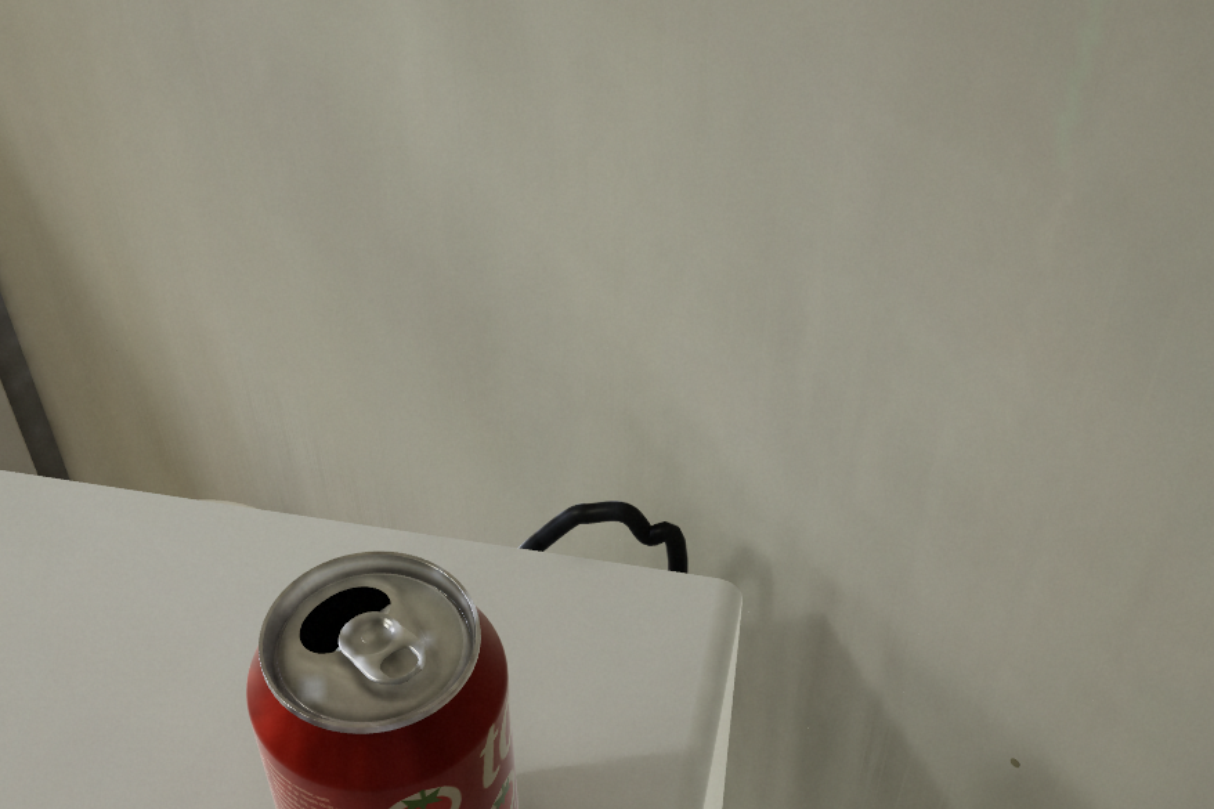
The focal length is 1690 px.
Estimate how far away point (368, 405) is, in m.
0.832
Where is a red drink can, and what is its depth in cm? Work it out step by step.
Position in the image: (380, 687)
Opposite edges: (265, 770), (514, 751)
Span in the image = sqrt((514 - 265)**2 + (770 - 751)**2) = 250 px
Physical span ~ 6.3 cm
Distance = focal length * physical span / span in the image = 1690 * 6.3 / 250 = 42.6 cm
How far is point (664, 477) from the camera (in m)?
0.632
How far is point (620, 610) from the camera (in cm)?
56.2
